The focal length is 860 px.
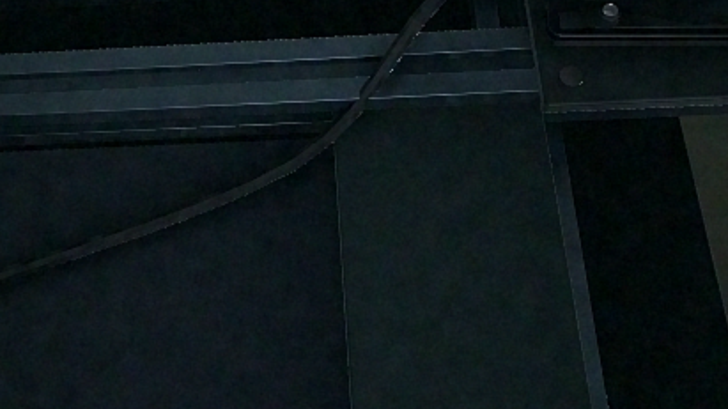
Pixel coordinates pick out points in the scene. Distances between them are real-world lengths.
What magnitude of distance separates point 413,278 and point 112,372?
0.123 meters

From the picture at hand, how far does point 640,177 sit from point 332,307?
0.150 m

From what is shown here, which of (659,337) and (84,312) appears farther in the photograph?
(659,337)

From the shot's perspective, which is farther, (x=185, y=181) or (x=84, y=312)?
(x=185, y=181)

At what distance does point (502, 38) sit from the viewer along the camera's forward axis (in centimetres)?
36.4

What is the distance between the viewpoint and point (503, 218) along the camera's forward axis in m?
0.346

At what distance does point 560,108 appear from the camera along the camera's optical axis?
0.348 meters

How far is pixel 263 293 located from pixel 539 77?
13.8 cm

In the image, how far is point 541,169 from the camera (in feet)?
1.161

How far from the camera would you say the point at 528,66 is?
0.365 meters

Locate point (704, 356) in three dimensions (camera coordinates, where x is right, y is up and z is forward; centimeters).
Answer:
(13.3, -6.0, 36.7)

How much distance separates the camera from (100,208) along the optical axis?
354 mm

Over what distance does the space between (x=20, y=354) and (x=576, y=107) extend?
9.41 inches

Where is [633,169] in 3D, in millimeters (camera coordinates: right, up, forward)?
(116, 16, 396)

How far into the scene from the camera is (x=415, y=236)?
34.2 cm

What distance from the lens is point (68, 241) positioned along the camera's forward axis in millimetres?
348

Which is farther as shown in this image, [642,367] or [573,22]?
[642,367]

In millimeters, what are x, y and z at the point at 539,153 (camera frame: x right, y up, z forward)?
(69, 21, 356)

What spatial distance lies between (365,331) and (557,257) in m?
0.078

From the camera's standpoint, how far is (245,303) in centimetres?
34.3

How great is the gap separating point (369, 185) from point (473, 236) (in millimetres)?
45
